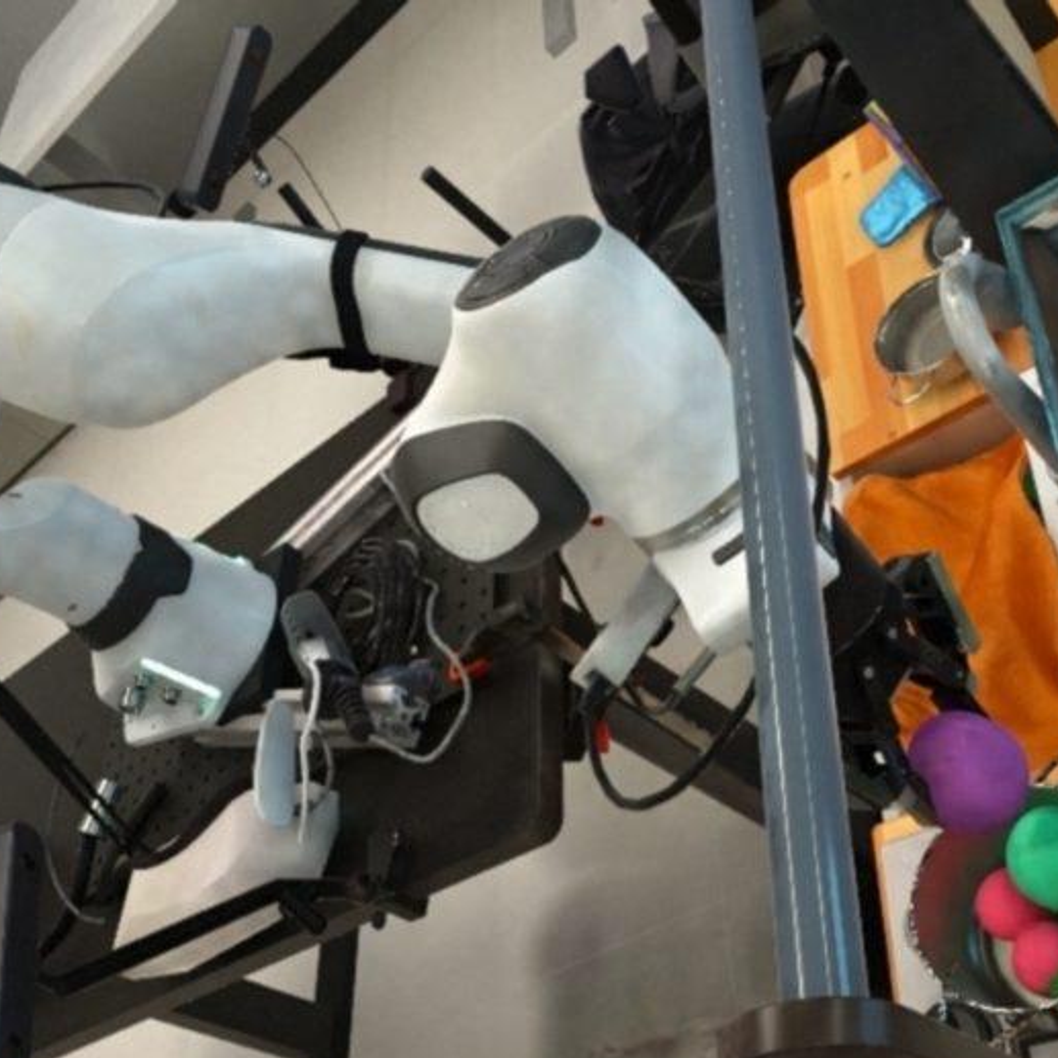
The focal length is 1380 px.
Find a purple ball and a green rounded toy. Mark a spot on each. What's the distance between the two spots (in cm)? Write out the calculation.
Purple ball: at (964, 745), depth ≈ 68.8 cm
Green rounded toy: at (1042, 844), depth ≈ 74.8 cm
Offset across the image ≈ 8.3 cm
Depth offset = 74.8 - 68.8 = 6.0 cm
Distance = √(offset across the image² + depth offset²) = √(8.3² + 6.0²) = 10.2 cm
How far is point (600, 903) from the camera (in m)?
1.93
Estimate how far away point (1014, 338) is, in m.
1.07
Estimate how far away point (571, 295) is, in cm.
56.3
